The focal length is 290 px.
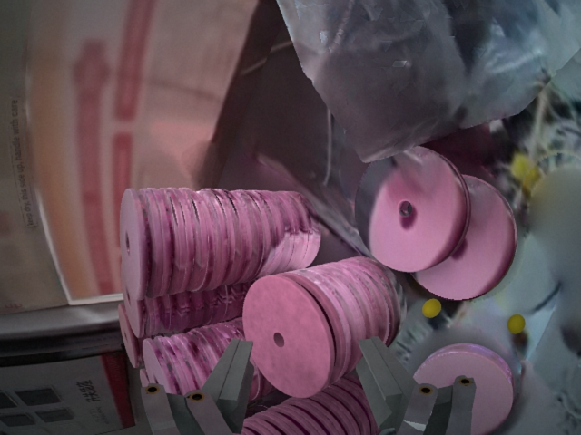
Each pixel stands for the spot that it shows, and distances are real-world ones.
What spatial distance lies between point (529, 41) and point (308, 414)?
32.3cm

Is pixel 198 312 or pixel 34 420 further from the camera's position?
pixel 34 420

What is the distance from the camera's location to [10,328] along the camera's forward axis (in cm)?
32.5

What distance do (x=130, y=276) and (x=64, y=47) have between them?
253 millimetres

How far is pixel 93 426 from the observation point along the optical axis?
0.57 metres

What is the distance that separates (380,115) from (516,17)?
125 mm

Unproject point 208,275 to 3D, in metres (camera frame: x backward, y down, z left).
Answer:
(-0.210, 0.044, 0.062)

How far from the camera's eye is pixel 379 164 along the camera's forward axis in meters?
0.20

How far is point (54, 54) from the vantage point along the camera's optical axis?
198 millimetres

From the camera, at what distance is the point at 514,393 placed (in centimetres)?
13.8

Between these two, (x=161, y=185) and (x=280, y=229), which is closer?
(x=280, y=229)

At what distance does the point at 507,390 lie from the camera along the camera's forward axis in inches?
5.32

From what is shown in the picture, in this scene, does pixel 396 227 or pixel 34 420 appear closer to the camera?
pixel 396 227

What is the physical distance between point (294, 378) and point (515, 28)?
27.3cm

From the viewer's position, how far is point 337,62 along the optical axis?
13.7 centimetres

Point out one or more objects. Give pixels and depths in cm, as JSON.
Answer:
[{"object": "pink spool", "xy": [280, 329], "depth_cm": 17.7}]

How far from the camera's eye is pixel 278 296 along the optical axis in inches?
7.01

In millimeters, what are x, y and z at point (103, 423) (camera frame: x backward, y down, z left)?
(-590, 631, 573)
